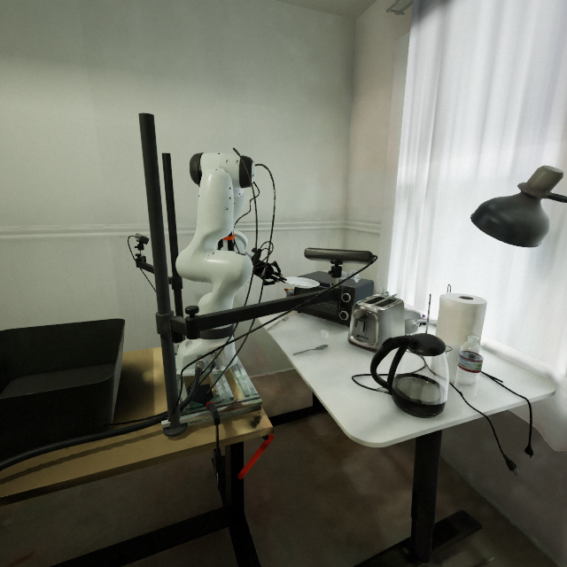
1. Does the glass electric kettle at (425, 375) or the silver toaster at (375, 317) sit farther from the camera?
The silver toaster
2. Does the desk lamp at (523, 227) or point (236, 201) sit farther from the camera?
Point (236, 201)
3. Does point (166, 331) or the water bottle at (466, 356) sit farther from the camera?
The water bottle at (466, 356)
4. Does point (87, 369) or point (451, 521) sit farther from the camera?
Point (451, 521)
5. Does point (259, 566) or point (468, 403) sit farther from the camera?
Point (259, 566)
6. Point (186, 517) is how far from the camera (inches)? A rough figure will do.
53 inches
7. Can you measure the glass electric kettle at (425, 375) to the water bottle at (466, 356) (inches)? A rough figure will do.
8 inches
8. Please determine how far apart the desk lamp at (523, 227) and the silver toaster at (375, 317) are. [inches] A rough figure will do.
22 inches
